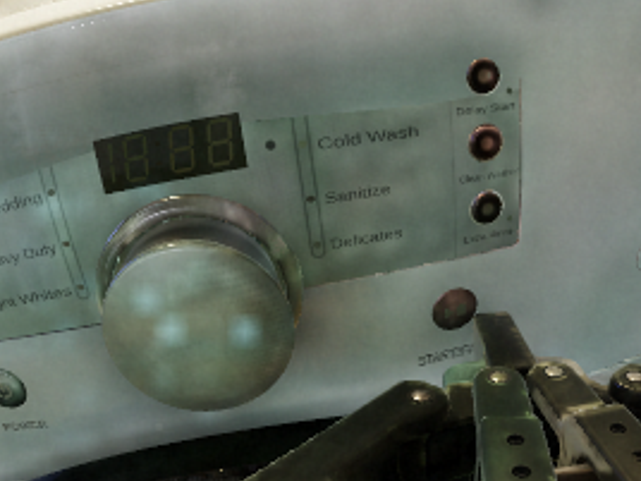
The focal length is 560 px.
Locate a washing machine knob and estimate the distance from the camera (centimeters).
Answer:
[230, 341], 13.6 centimeters

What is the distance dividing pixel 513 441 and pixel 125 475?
0.145 metres

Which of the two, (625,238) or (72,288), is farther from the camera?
(625,238)

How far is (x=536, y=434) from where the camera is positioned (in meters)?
0.087

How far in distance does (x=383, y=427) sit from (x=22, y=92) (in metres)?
0.122

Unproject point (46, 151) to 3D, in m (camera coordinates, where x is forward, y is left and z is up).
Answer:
(0.138, 0.074, 0.024)

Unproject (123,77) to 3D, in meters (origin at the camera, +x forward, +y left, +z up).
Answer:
(0.134, 0.051, 0.042)

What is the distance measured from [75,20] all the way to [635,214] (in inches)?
7.35

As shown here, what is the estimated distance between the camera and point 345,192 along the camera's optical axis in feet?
0.504

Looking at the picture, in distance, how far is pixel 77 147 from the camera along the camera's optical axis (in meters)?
0.139

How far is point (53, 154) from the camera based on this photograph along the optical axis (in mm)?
138

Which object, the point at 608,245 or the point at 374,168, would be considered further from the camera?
the point at 608,245

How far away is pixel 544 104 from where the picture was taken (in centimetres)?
15.3

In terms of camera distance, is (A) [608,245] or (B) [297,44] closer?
(B) [297,44]

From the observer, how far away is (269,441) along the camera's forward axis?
181 mm

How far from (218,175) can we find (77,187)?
4.0 centimetres

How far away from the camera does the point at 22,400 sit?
0.547 feet

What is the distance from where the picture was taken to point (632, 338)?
0.659 ft
